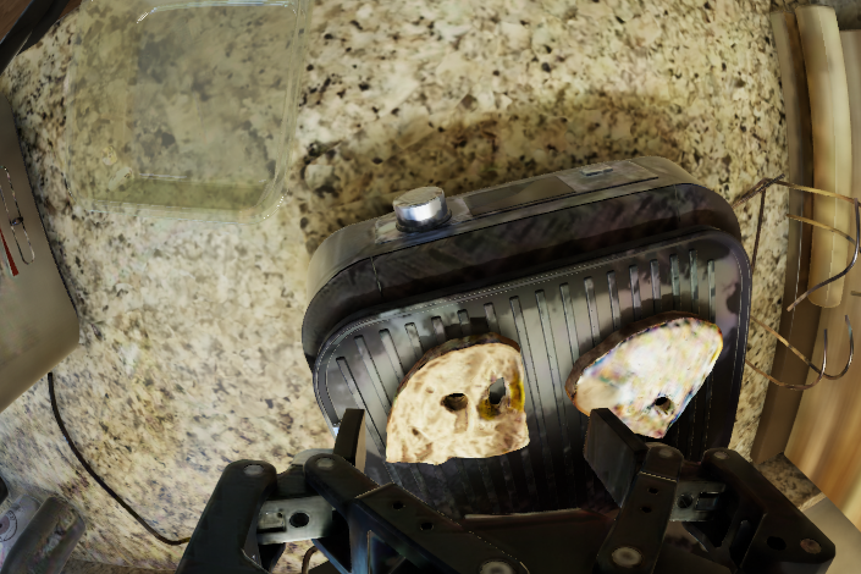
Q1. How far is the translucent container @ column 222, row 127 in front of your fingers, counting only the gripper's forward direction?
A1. 12.4 cm

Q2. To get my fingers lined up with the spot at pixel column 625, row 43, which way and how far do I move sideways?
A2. right by 13.2 cm

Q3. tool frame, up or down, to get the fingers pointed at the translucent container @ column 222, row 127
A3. up

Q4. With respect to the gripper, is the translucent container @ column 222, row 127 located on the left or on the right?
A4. left

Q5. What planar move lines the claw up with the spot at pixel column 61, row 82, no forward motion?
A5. left by 31.0 cm, up by 21.1 cm

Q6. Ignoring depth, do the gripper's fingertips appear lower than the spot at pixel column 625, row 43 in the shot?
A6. yes

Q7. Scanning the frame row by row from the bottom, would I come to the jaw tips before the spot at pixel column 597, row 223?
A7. yes

